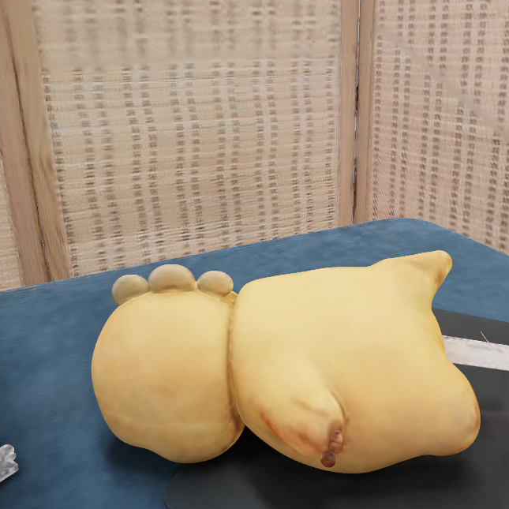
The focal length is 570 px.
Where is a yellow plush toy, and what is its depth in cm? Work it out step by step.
Position in the image: (360, 358)
Edge pixels: (300, 272), (310, 466)
Apparent size = √((310 - 300)² + (466 - 272)²) = 194 px
Actual size ≈ 9.9 cm
Depth = focal length × actual size / apparent size = 570 × 9.9 / 194 = 29.1 cm
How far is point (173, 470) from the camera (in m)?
0.307
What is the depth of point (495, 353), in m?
0.334
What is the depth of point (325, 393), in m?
0.255
